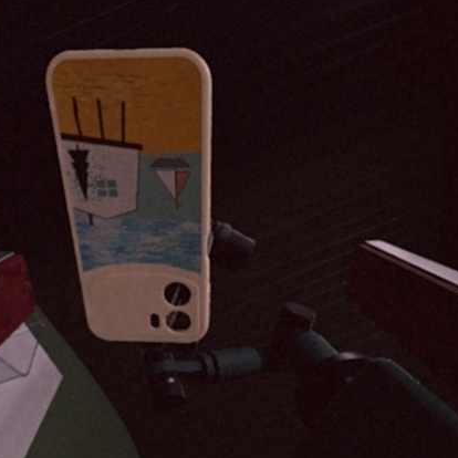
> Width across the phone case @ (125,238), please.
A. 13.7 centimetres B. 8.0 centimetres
B
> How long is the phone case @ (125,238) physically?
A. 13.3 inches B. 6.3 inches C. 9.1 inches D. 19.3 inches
B
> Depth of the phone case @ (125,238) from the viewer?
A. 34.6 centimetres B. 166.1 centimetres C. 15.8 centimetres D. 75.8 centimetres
C
